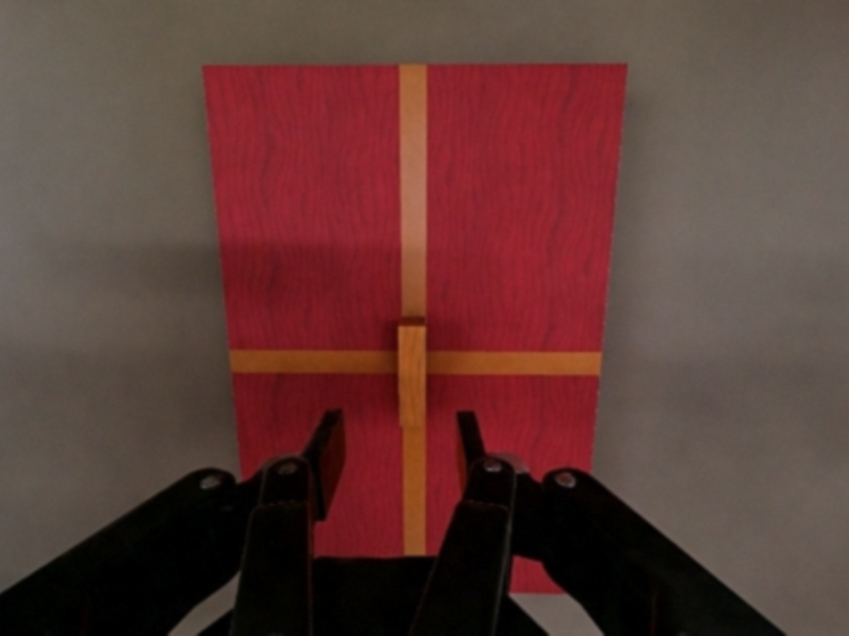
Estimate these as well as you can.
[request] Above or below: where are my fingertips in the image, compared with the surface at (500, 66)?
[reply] Below.
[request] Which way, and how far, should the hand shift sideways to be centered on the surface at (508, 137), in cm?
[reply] Right by 5.3cm.
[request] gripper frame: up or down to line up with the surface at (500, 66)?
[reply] Up.
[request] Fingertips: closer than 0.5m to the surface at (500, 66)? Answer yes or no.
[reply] Yes.
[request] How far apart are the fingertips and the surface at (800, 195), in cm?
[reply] Approximately 29.5cm.
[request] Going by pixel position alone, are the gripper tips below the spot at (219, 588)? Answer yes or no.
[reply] No.
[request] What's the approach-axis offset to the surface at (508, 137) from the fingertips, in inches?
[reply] Approximately 3.4in.
